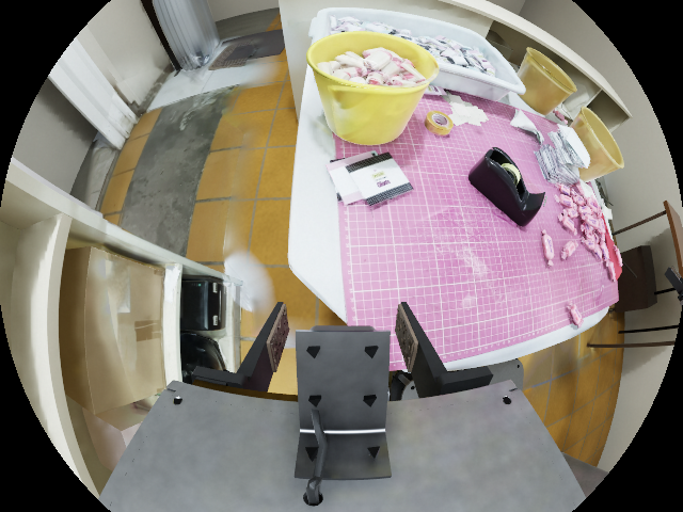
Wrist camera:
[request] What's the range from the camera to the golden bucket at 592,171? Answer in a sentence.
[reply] The camera is 273 mm from the golden bucket at 592,171.
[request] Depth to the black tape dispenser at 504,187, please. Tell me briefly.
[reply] About 251 mm.
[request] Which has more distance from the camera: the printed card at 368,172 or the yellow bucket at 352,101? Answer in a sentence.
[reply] My answer is the printed card.
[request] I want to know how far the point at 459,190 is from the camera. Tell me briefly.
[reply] Approximately 292 mm.
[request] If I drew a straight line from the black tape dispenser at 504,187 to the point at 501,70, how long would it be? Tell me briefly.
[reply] About 340 mm, straight-line.
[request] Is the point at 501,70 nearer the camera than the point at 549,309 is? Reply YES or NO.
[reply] NO
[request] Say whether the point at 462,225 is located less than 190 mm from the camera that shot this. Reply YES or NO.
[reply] NO
